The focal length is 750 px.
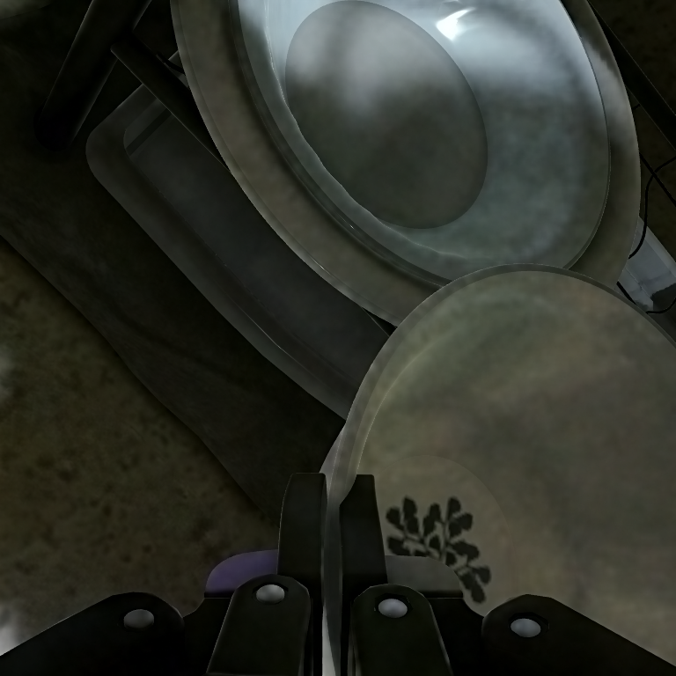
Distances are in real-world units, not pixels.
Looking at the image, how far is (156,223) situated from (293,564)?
0.175 meters

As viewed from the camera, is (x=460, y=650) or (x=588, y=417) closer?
(x=460, y=650)

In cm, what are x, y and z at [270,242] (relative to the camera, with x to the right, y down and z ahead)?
(-2.8, -4.0, 31.1)

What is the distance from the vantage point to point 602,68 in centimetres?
35.2

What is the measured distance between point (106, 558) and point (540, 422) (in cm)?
16.7

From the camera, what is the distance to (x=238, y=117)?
0.234 m

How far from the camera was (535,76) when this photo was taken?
340 mm

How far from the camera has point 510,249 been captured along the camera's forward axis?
0.295m

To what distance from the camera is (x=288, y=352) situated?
0.285 meters

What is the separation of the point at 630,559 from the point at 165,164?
21.7 centimetres

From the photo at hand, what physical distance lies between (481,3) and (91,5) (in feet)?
0.594

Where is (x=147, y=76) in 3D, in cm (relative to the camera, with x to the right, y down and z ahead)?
(-6.2, -8.6, 24.6)

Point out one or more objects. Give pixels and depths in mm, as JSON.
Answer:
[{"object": "black dish rack", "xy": [79, 86], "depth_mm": 263}]

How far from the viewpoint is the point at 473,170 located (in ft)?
1.099

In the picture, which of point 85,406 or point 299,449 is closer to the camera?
point 85,406

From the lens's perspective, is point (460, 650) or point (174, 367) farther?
point (174, 367)

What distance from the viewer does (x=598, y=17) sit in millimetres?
398

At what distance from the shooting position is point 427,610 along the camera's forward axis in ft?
0.358
